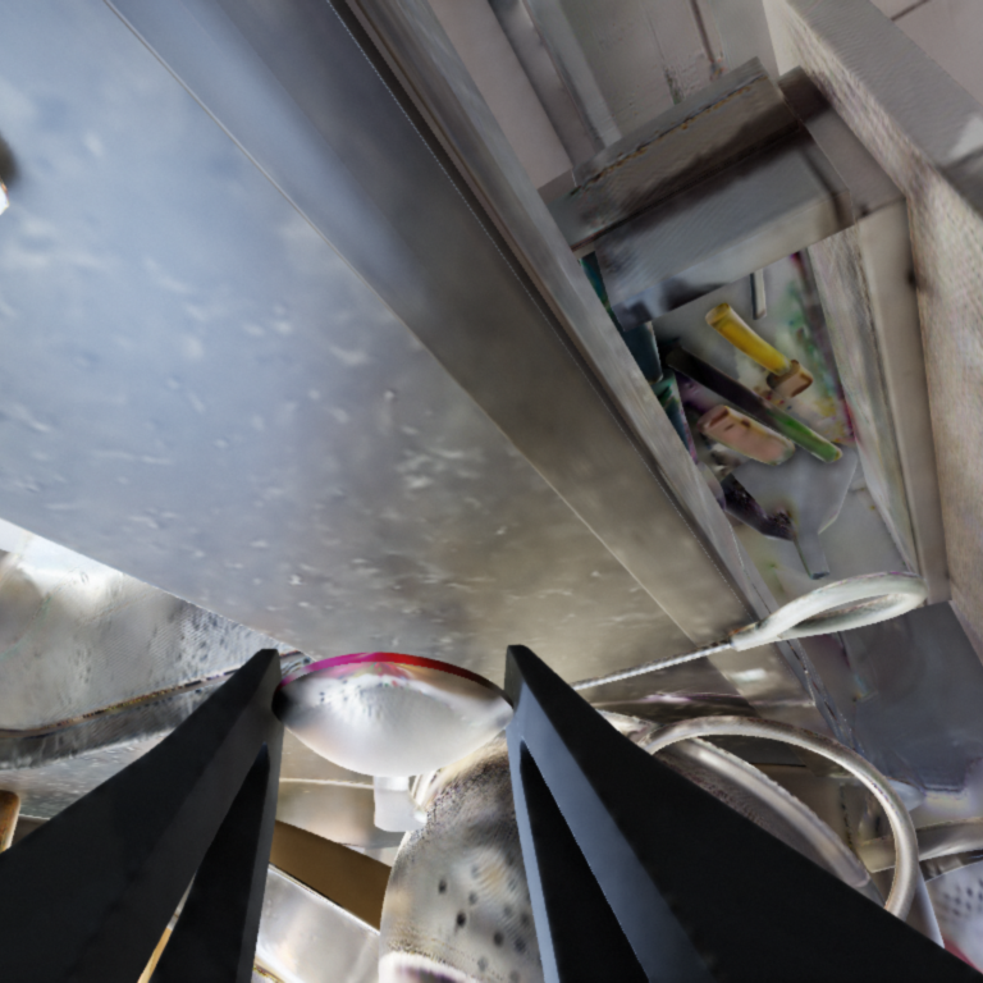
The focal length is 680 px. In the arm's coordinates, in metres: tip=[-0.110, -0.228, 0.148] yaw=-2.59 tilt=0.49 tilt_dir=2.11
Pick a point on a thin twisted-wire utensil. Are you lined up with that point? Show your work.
Thin twisted-wire utensil: pixel (905, 586)
Going straight down, the gripper lands at: (390, 427)
Gap right in the image ≈ 0.119 m
Gap up in the image ≈ -0.035 m
Image right, in the arm's axes = (cos(yaw), sin(yaw)) = (cos(-2.59), sin(-2.59)) = (-0.852, -0.524)
Image up, in the arm's axes = (-sin(yaw), cos(yaw)) = (0.524, -0.852)
Move = gap right × image right + gap up × image up = 0.119 × (-0.852, -0.524) + (-0.035) × (0.524, -0.852) = (-0.120, -0.033) m
Goal = tip + move = (-0.110, -0.228) + (-0.120, -0.033) = (-0.230, -0.261) m
Distance to move = √((-0.120)² + (-0.033)²) = 0.124 m
Lined up (within 0.02 m)? 0.124 ≥ 0.02, so no
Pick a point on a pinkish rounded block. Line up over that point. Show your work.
Pinkish rounded block: pixel (735, 438)
Going straight down, the gripper lands at: (390, 427)
Gap right in the image ≈ 0.221 m
Gap up in the image ≈ -0.237 m
Image right, in the arm's axes = (cos(yaw), sin(yaw)) = (cos(-2.59), sin(-2.59)) = (-0.852, -0.524)
Image up, in the arm's axes = (-sin(yaw), cos(yaw)) = (0.524, -0.852)
Move = gap right × image right + gap up × image up = 0.221 × (-0.852, -0.524) + (-0.237) × (0.524, -0.852) = (-0.312, 0.086) m
Goal = tip + move = (-0.110, -0.228) + (-0.312, 0.086) = (-0.422, -0.142) m
Distance to move = √((-0.312)² + 0.086²) = 0.324 m
Lined up before the move (within 0.02 m)? 0.324 ≥ 0.02, so no
